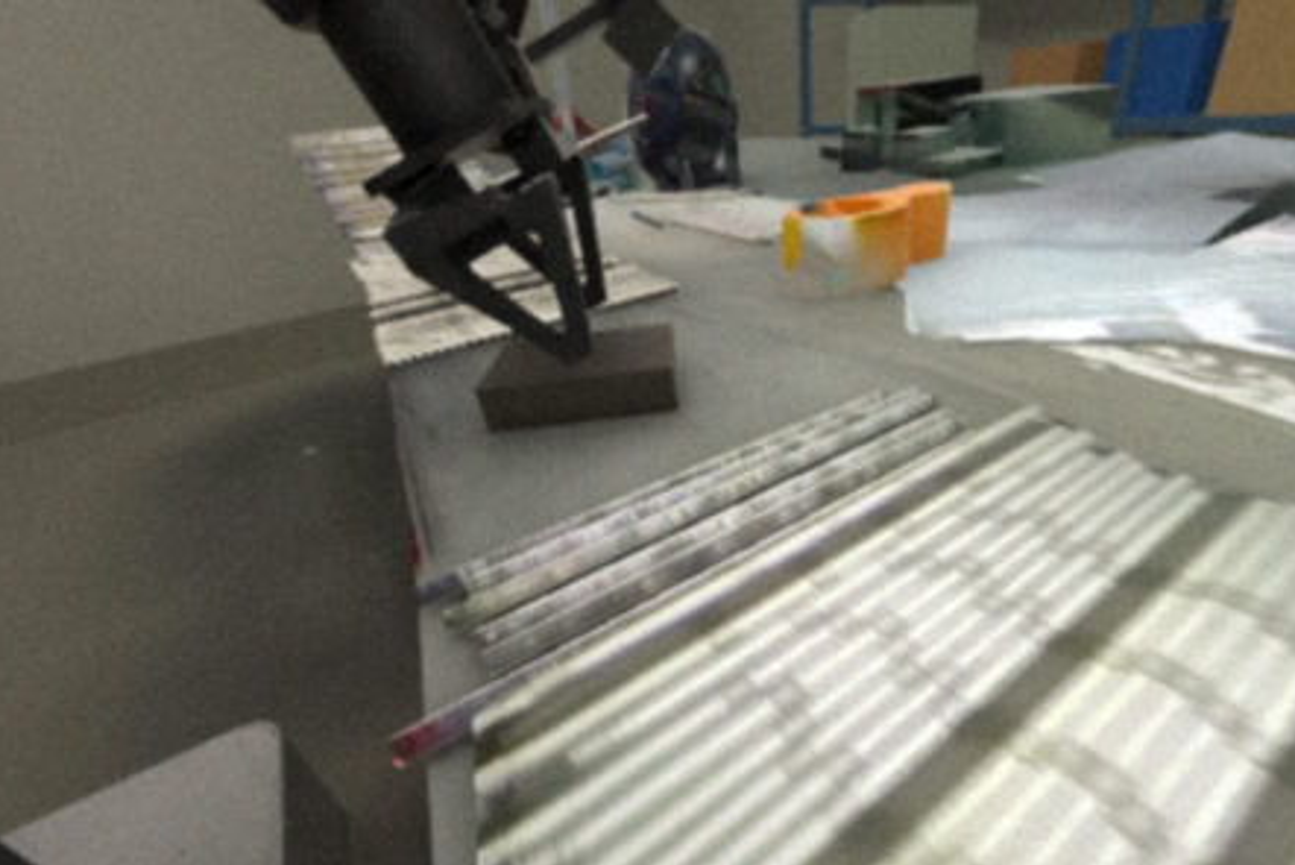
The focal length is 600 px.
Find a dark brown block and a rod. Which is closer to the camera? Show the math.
Dark brown block: at (640, 373), depth: about 29.6 cm
Rod: at (640, 561), depth: about 20.1 cm
Comparison: 20.1 < 29.6
Closer to the camera: rod
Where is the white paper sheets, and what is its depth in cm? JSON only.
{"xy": [1123, 192], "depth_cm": 59.4}
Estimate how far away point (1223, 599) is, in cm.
14.9
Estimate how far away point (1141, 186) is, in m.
0.602
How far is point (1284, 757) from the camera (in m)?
0.114
